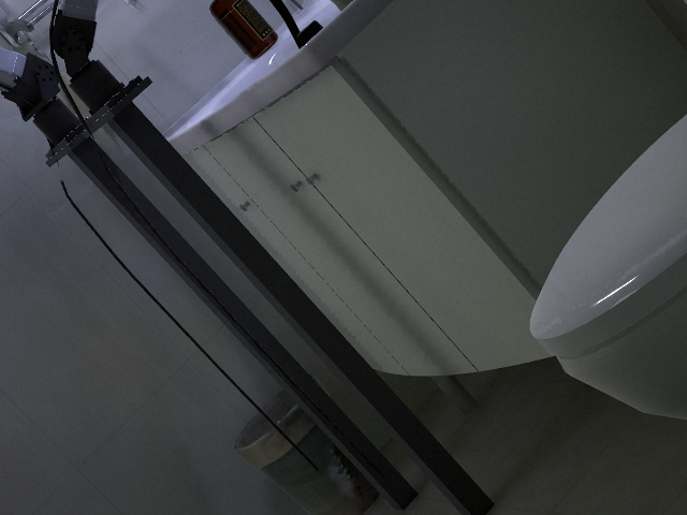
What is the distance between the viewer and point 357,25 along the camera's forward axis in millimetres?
2218

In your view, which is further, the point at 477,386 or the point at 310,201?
the point at 477,386

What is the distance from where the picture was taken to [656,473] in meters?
2.303

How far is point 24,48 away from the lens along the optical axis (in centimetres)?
314.6

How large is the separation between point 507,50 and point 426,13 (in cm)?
13.3

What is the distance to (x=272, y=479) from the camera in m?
3.094

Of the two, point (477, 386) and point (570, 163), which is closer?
point (570, 163)

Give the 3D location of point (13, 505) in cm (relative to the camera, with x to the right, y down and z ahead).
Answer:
(-62.7, 47.2, 306.0)

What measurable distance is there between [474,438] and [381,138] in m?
0.885

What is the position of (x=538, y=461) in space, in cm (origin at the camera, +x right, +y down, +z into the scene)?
(32.3, 33.9, 265.8)

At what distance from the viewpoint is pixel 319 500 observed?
3.070 meters

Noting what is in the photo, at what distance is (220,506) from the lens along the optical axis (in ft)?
10.500

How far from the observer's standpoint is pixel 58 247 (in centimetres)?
313.4

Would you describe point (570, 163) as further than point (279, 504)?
No

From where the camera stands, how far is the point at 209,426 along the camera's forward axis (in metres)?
3.207

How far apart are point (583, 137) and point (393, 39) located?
1.059 ft

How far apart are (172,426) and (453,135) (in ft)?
3.793
